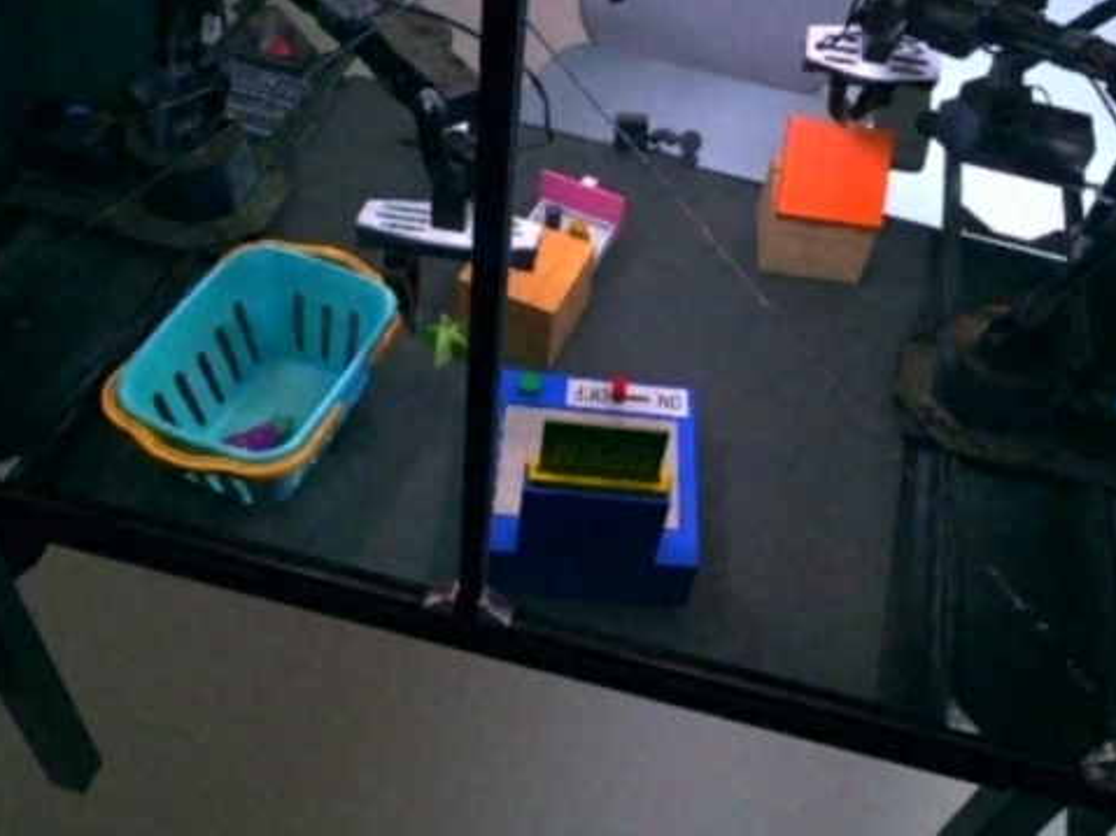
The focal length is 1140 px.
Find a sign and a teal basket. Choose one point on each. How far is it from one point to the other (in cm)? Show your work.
Sign: at (592, 450), depth ≈ 92.0 cm
Teal basket: at (248, 476), depth ≈ 95.6 cm
Difference in the image plane ≈ 29.3 cm
Depth difference = 95.6 - 92.0 = 3.6 cm
Total distance = √(difference in the image plane² + depth difference²) = √(29.3² + 3.6²) = 29.5 cm
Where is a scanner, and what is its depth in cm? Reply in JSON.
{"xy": [630, 564], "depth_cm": 102.0}
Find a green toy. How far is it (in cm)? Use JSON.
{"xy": [439, 341], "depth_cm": 100.1}
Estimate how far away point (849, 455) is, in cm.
123.5
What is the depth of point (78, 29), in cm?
133.6
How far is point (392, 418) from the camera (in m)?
1.17
